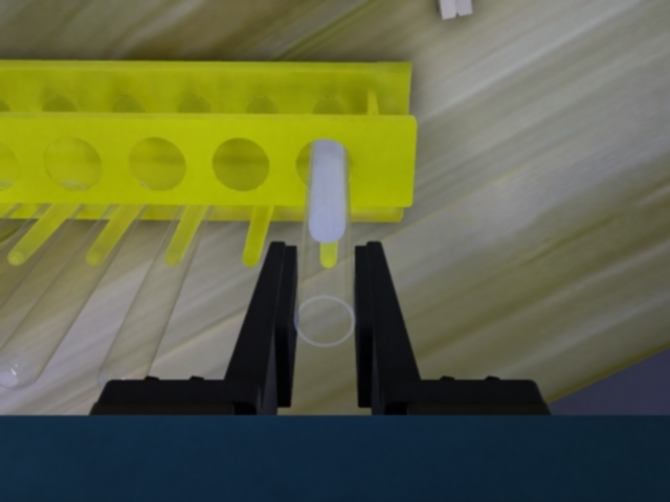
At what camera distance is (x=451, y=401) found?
117 mm

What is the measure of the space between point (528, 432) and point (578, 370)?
1.095 feet

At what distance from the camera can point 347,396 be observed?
423 mm

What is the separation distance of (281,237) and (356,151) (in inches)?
4.89

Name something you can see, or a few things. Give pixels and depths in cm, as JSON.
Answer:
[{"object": "empty test tube", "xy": [25, 341], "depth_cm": 22.2}]

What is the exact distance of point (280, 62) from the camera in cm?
33.2

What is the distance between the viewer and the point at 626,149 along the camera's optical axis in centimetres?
35.3

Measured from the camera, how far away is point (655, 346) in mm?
405

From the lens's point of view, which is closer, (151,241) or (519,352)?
(151,241)

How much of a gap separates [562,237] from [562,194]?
0.03m

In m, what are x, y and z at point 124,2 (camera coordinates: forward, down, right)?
(0.324, -0.115, -0.098)

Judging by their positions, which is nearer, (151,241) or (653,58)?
(653,58)

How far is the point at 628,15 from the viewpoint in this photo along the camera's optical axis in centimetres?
32.5

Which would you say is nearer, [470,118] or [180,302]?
[470,118]

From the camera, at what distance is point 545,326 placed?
40.0 cm

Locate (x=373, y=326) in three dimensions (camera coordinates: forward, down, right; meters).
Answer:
(0.151, 0.016, 0.008)

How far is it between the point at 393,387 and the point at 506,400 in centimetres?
1.9

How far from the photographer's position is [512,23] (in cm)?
32.7
